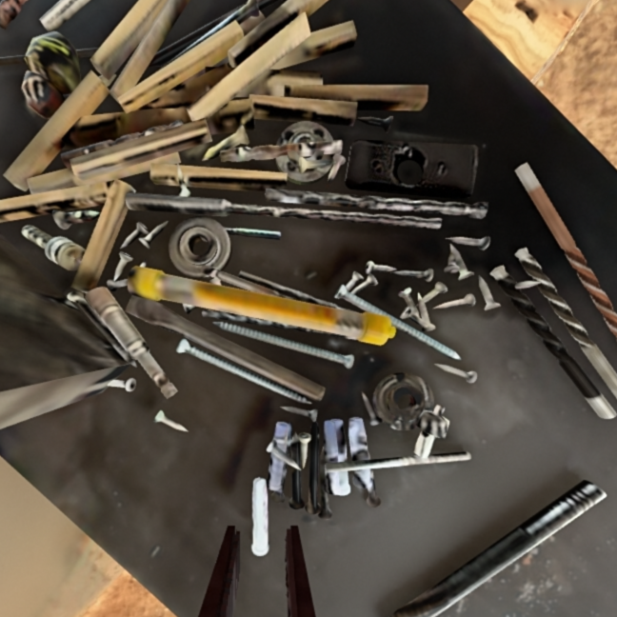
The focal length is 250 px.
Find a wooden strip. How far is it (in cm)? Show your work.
Position in the image: (288, 109)
Opposite edges: (253, 106), (355, 114)
Size in the image = sqrt((355 - 253)^2 + (114 - 106)^2) = 102 px
Real size: about 5.2 cm
Distance = focal length * real size / size in the image = 250 * 5.2 / 102 = 12.7 cm
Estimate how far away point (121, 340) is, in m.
0.13
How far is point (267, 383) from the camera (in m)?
0.13
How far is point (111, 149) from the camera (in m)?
0.12
